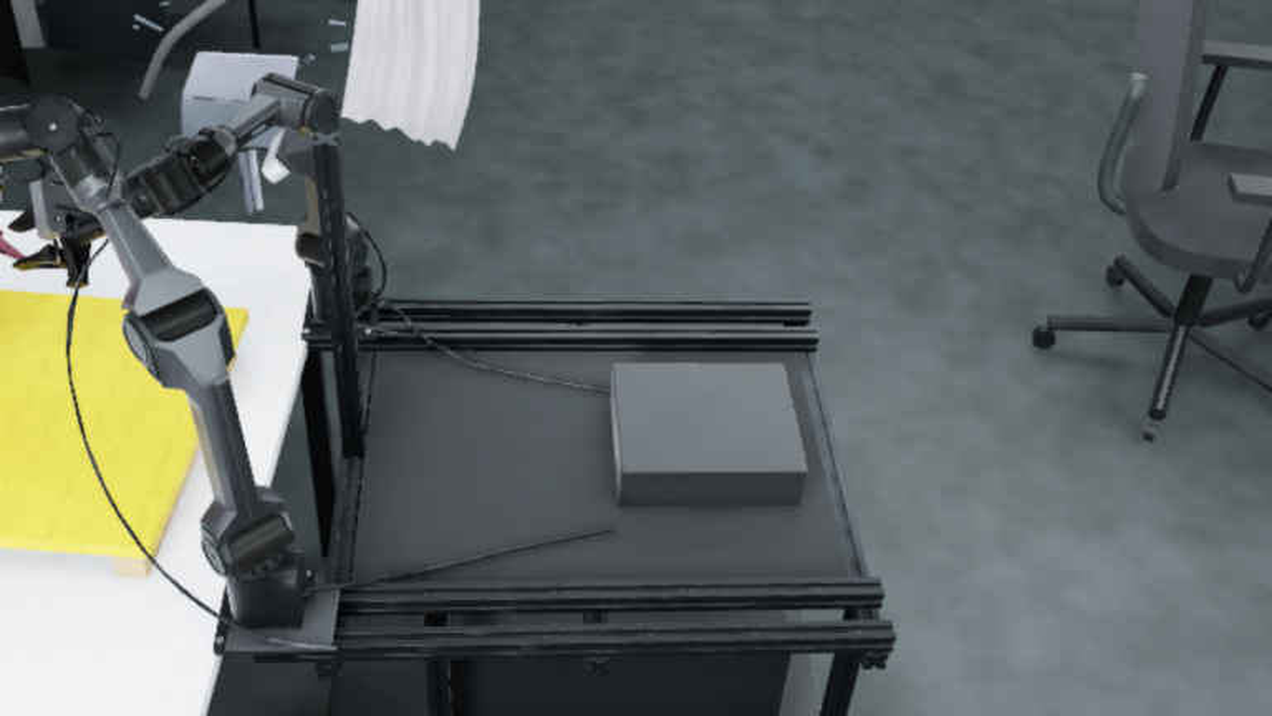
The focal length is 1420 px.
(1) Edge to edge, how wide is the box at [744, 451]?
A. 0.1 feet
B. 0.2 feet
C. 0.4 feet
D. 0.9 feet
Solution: D
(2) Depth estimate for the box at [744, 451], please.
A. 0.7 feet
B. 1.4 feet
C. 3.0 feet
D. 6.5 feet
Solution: D
